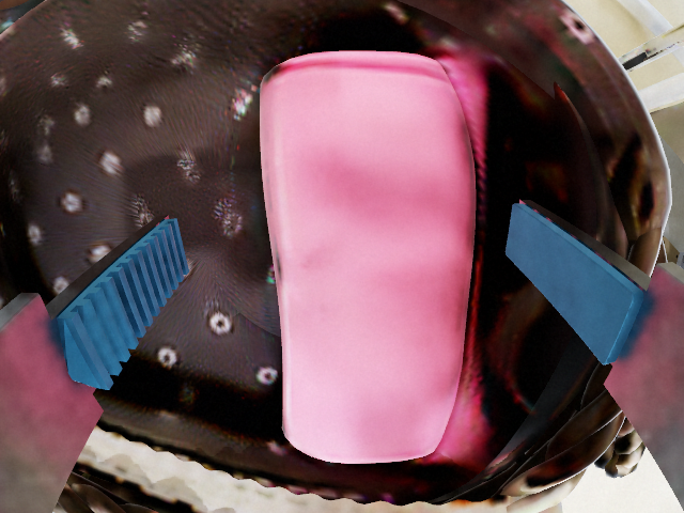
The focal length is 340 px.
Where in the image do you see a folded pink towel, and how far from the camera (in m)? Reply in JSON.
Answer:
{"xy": [332, 217], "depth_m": 0.100}

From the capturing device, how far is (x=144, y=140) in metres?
0.147

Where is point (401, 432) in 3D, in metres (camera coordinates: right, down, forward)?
(0.019, 0.057, 0.099)

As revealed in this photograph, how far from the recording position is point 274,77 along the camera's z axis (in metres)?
0.105

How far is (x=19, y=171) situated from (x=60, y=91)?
0.162 feet

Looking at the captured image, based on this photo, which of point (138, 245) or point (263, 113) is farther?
point (263, 113)

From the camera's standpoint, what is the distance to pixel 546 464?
76 mm

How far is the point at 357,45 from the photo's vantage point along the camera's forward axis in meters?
0.105

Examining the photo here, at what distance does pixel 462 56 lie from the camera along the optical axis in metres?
0.095

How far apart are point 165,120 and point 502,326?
0.174 metres

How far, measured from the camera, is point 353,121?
97 millimetres

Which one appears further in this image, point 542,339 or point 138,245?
point 542,339

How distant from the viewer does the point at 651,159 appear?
0.200 feet

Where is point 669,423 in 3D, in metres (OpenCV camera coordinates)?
(0.052, 0.026, 0.031)

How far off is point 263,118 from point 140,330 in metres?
0.083

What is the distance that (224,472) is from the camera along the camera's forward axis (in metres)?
0.101

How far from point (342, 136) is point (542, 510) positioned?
131mm

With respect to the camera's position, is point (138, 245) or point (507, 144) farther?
point (507, 144)
